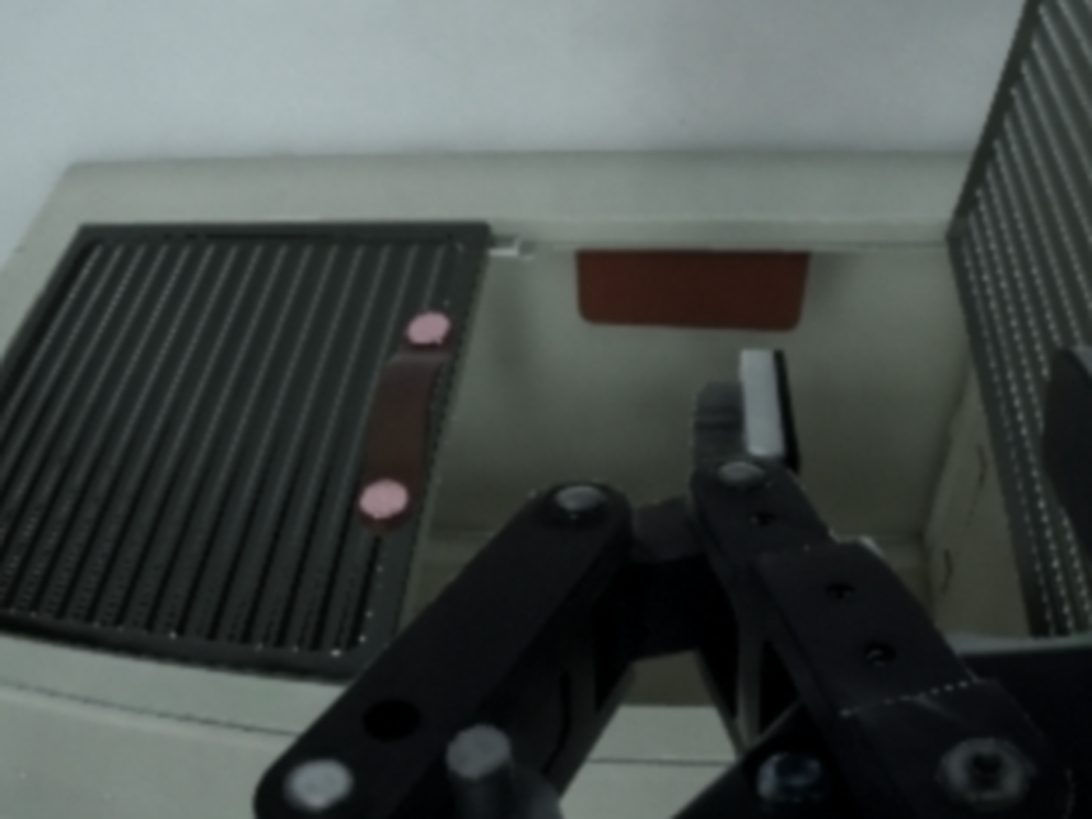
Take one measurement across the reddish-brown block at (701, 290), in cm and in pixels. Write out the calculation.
Physical span ≈ 9.7 cm
Opposite edges: (577, 290), (805, 290)
Span in the image = 805 - 577 = 228 px
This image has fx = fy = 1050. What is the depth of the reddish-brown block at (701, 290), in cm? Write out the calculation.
Distance from the camera = focal length * physical span / span in the image = 1050 * 9.7 / 228 = 44.7 cm
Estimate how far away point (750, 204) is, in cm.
42.3
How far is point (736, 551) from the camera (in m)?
0.104
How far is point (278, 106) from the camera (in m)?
0.442
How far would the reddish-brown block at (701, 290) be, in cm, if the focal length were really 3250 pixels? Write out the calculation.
Distance from the camera = focal length * physical span / span in the image = 3250 * 9.7 / 228 = 138.3 cm
